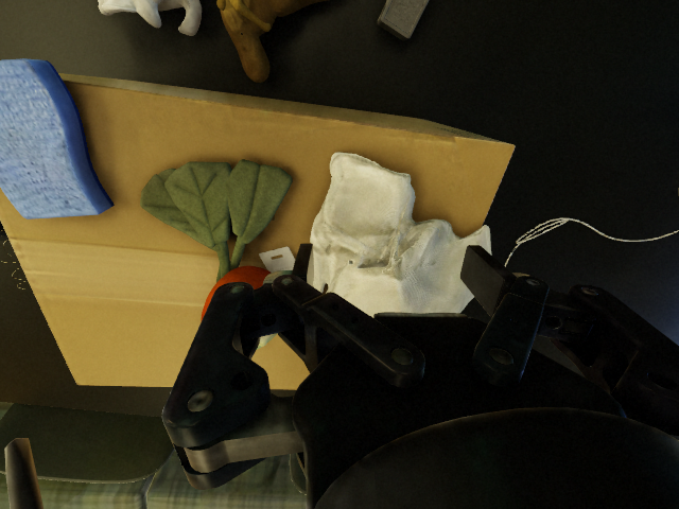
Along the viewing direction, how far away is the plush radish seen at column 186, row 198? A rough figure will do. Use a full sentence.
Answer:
In camera coordinates, the plush radish seen at column 186, row 198 has a depth of 26 cm.
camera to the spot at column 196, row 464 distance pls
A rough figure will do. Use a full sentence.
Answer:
Measured from the camera, the spot at column 196, row 464 is 7 cm away.
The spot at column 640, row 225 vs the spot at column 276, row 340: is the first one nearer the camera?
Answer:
no
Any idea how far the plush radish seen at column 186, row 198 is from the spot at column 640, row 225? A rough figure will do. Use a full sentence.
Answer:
The plush radish seen at column 186, row 198 and the spot at column 640, row 225 are 88 cm apart.
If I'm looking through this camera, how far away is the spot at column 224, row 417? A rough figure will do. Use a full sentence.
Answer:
The distance from the camera to the spot at column 224, row 417 comes out to 7 cm.
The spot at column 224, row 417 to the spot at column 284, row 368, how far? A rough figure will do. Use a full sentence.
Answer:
Going straight from the spot at column 224, row 417 to the spot at column 284, row 368 covers 35 cm.
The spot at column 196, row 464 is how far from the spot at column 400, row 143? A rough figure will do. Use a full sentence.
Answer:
From the spot at column 400, row 143 to the spot at column 196, row 464 it is 26 cm.
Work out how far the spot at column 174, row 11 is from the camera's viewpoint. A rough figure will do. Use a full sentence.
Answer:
The scene depth at the spot at column 174, row 11 is 40 cm.
